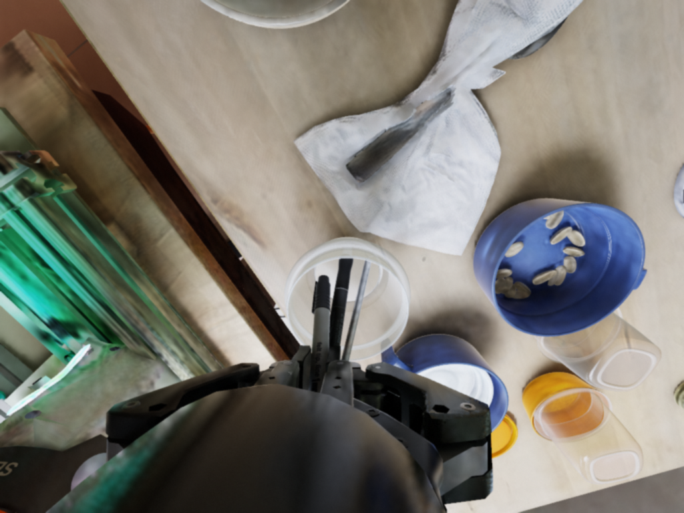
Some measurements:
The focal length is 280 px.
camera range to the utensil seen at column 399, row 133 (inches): 8.2
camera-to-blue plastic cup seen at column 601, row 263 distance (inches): 9.1
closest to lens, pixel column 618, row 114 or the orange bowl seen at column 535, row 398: pixel column 618, row 114
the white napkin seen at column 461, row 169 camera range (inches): 8.8
